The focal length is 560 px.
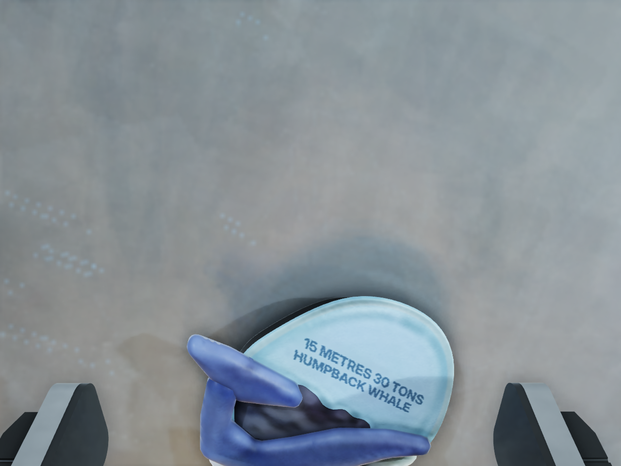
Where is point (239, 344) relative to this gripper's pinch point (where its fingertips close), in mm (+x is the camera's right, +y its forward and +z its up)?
(-15, 9, 8)

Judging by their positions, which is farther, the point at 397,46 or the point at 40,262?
the point at 40,262

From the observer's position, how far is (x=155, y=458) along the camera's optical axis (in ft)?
0.511

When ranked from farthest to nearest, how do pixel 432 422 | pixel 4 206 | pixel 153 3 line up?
pixel 432 422, pixel 4 206, pixel 153 3

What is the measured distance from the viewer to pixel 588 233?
11.5 cm

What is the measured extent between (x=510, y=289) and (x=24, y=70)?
0.105m

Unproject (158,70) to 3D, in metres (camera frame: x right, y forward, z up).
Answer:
(-0.027, 0.098, 0.028)

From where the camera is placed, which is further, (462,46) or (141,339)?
(141,339)

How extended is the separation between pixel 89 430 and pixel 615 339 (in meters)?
0.118

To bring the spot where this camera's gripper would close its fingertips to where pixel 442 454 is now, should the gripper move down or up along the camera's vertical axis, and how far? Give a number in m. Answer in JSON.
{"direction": "down", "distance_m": 0.026}

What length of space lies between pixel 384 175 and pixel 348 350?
0.130 feet

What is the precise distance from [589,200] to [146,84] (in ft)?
0.286

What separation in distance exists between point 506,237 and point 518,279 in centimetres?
1.2

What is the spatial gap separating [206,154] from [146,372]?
6.2 cm

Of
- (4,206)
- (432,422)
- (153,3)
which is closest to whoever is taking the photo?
(153,3)

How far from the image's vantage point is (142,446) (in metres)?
0.153

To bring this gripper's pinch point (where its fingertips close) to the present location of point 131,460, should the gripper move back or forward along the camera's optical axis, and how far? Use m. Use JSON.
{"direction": "forward", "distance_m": 0.033}

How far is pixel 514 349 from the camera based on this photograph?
0.132m

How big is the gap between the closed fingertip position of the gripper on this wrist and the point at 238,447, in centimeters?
2.3

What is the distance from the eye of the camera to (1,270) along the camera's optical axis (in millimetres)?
121

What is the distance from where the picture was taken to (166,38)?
9.5 cm

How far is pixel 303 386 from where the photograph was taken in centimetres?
12.8

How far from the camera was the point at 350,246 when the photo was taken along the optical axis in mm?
117

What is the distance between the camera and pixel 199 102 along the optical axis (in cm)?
10.1

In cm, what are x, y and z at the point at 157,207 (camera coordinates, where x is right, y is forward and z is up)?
(-3.1, 11.3, 0.5)

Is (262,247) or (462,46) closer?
(462,46)

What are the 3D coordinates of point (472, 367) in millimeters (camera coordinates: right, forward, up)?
(39, 135, -32)
